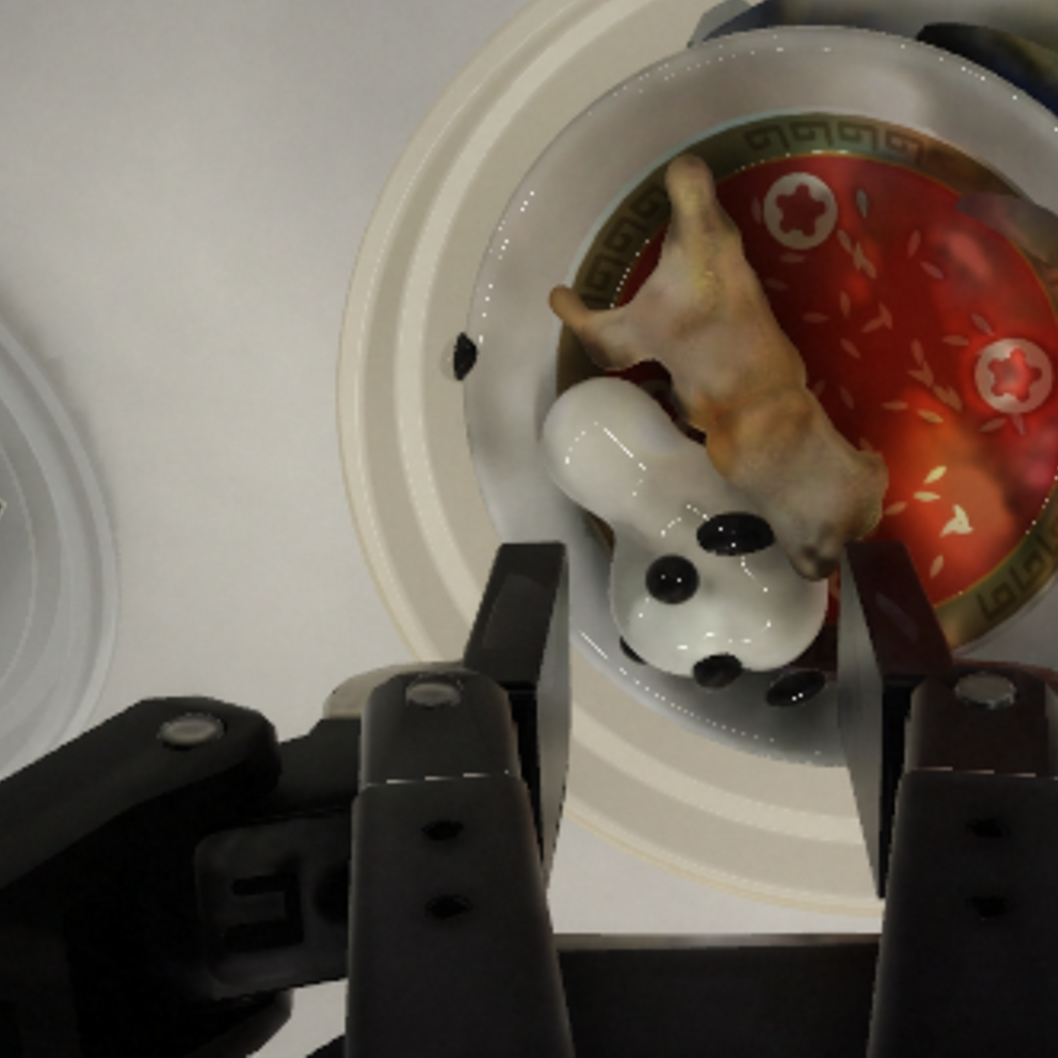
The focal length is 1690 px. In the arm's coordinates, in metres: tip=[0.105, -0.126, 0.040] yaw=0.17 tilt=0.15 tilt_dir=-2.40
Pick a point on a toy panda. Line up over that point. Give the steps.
Toy panda: at (685, 538)
Going straight down, the gripper lands at: (712, 586)
Gap right in the image: about -0.004 m
Gap up in the image: about 0.005 m
Image right, in the arm's axes = (cos(yaw), sin(yaw)) = (cos(0.17), sin(0.17)) = (0.986, 0.169)
Image up, in the arm's axes = (-sin(yaw), cos(yaw)) = (-0.169, 0.986)
Move = gap right * image right + gap up * image up = -0.004 * (0.986, 0.169) + 0.005 * (-0.169, 0.986) = (-0.005, 0.004) m
Target = tip + move = (0.105, -0.126) + (-0.005, 0.004) = (0.100, -0.122) m
Distance to move = sqrt((-0.005)^2 + 0.004^2) = 0.006 m
Lined up before the move (within 0.02 m)? 0.006 < 0.02, so yes
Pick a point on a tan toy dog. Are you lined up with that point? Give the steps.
Tan toy dog: at (775, 436)
Going straight down, the gripper lands at: (712, 586)
Gap right in the image: about 0.006 m
Gap up in the image: about 0.017 m
Image right, in the arm's axes = (cos(yaw), sin(yaw)) = (cos(0.17), sin(0.17)) = (0.986, 0.169)
Image up, in the arm's axes = (-sin(yaw), cos(yaw)) = (-0.169, 0.986)
Move = gap right * image right + gap up * image up = 0.006 * (0.986, 0.169) + 0.017 * (-0.169, 0.986) = (0.003, 0.018) m
Target = tip + move = (0.105, -0.126) + (0.003, 0.018) = (0.108, -0.108) m
Distance to move = sqrt(0.003^2 + 0.018^2) = 0.018 m
Lined up (within 0.02 m)? 0.018 < 0.02, so yes
